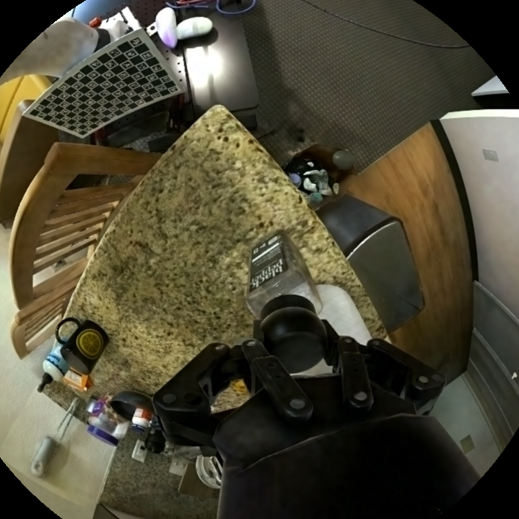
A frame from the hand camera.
Query: With depth held fixed, what translation aligns the gripper with the wooden chair @ (29,219) (m)? Answer in JSON. Count right and up as positive.
Result: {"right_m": -0.404, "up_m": 0.120}
Query: Looking at this wrist-camera photo, should the end effector go up or down to be pointed right at the black mug @ (77,346)? Answer in JSON.
Result: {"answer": "down"}
Query: To have my jaws aim straight at the calibration board @ (133,56), which way in my camera view: up or down? Answer in JSON.
Result: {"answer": "up"}
